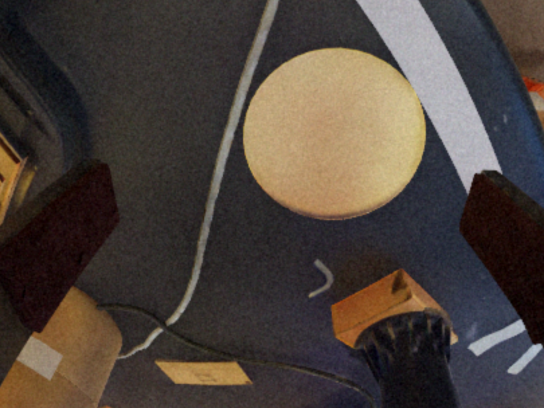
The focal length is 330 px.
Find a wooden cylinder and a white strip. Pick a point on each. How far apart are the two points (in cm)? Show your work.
Wooden cylinder: pixel (337, 156), depth ~ 12.9 cm
White strip: pixel (469, 130), depth ~ 12.4 cm
Gap in the image plane ~ 5.7 cm
Depth gap = 12.9 - 12.4 = 0.5 cm
Straight-line distance = sqrt(gap in the image plane**2 + depth gap**2) = sqrt(5.7**2 + 0.5**2) = 5.7 cm
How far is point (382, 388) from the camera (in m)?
0.131
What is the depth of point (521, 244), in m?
0.052
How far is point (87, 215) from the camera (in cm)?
6.1
